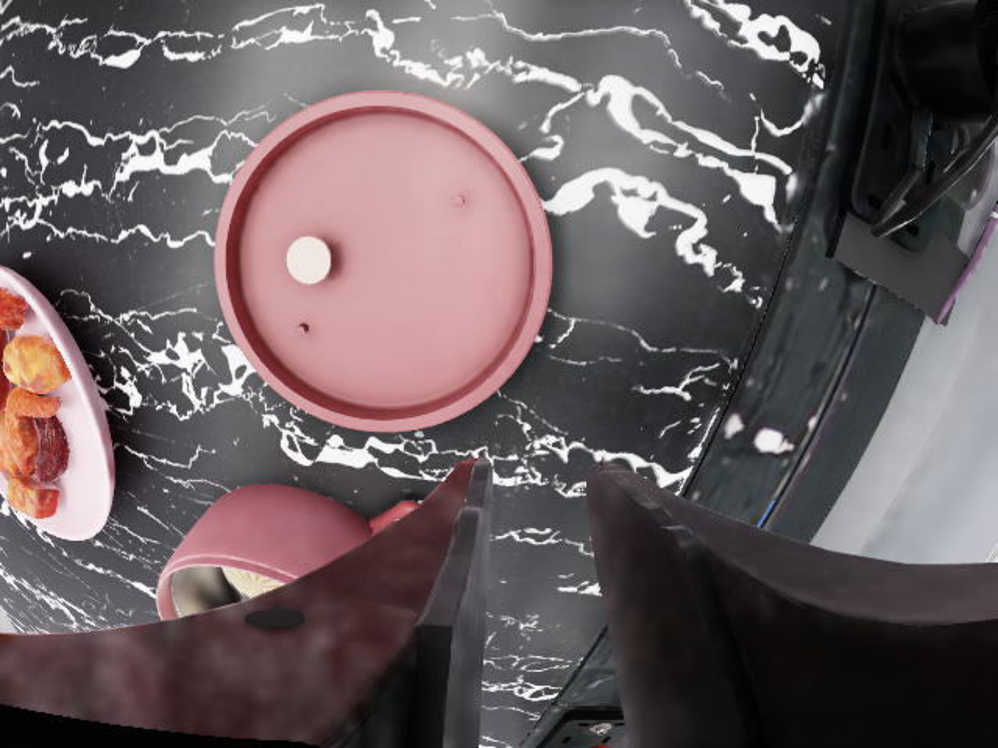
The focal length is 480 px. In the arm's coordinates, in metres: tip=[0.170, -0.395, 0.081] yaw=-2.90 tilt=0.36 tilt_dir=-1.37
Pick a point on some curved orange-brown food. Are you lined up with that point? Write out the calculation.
Curved orange-brown food: pixel (41, 407)
Going straight down, the gripper lands at: (513, 314)
Error right in the image ~ -0.280 m
Error up in the image ~ -0.039 m
Image right, in the arm's axes = (cos(yaw), sin(yaw)) = (cos(-2.90), sin(-2.90)) = (-0.971, -0.239)
Image up, in the arm's axes = (-sin(yaw), cos(yaw)) = (0.239, -0.971)
Move = error right * image right + error up * image up = -0.280 * (-0.971, -0.239) + (-0.039) * (0.239, -0.971) = (0.263, 0.105) m
Goal = tip + move = (0.170, -0.395) + (0.263, 0.105) = (0.433, -0.290) m
Distance to move = sqrt(0.263**2 + 0.105**2) = 0.283 m
Lined up (within 0.02 m)? 0.283 >= 0.02, so no
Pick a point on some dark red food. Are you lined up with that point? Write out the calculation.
Dark red food: pixel (56, 468)
Going straight down, the gripper lands at: (513, 314)
Error right in the image ~ -0.295 m
Error up in the image ~ -0.086 m
Image right, in the arm's axes = (cos(yaw), sin(yaw)) = (cos(-2.90), sin(-2.90)) = (-0.971, -0.239)
Image up, in the arm's axes = (-sin(yaw), cos(yaw)) = (0.239, -0.971)
Move = error right * image right + error up * image up = -0.295 * (-0.971, -0.239) + (-0.086) * (0.239, -0.971) = (0.266, 0.154) m
Goal = tip + move = (0.170, -0.395) + (0.266, 0.154) = (0.436, -0.241) m
Distance to move = sqrt(0.266**2 + 0.154**2) = 0.307 m
Lined up (within 0.02 m)? 0.307 >= 0.02, so no
